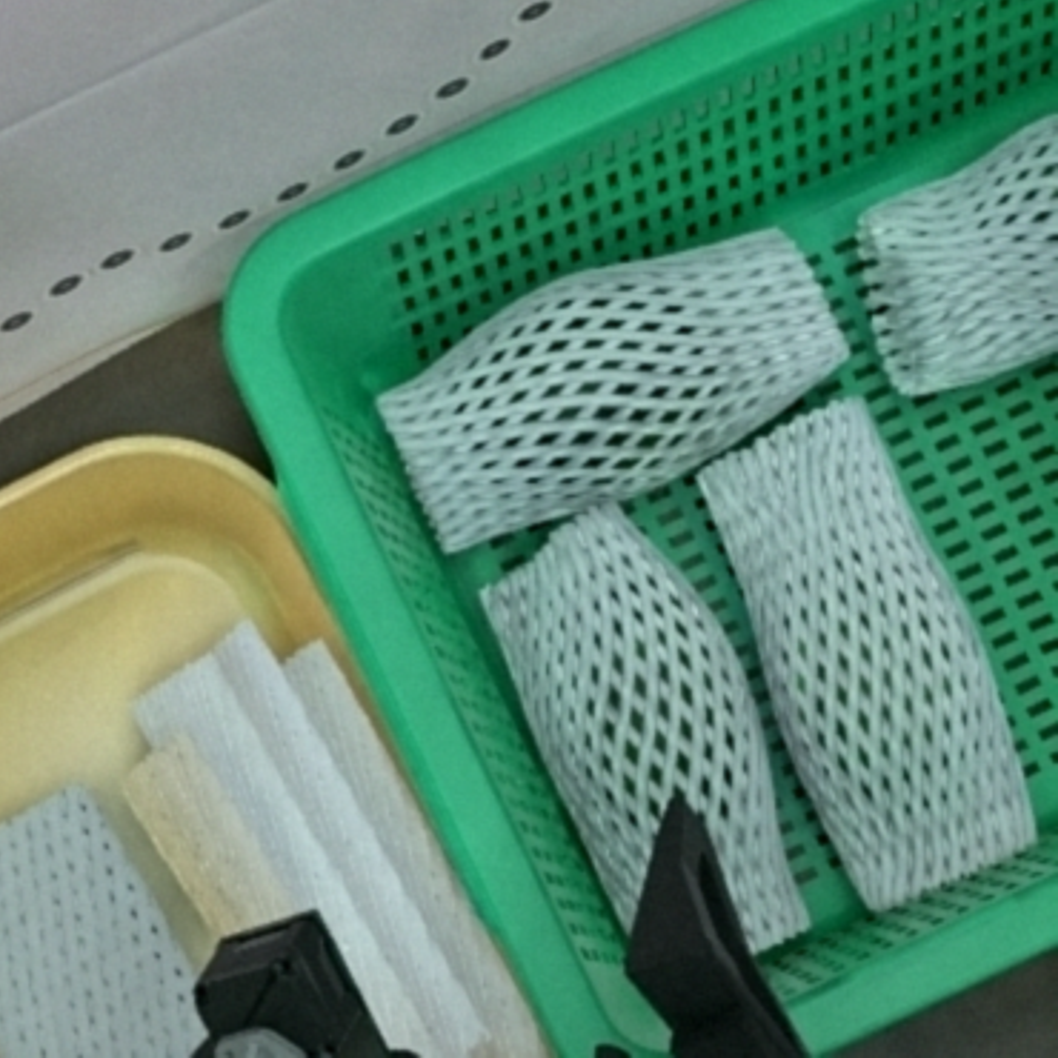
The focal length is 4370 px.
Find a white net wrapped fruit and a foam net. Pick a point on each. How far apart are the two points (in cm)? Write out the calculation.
White net wrapped fruit: at (1010, 273), depth ≈ 124.5 cm
Foam net: at (230, 893), depth ≈ 122.5 cm
Difference across the image ≈ 28.2 cm
Depth difference = 124.5 - 122.5 = 2.0 cm
Straight-line distance = √(difference across the image² + depth difference²) = √(28.2² + 2.0²) = 28.3 cm
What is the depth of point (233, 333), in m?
1.202
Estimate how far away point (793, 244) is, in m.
1.266
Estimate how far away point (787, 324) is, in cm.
125.7
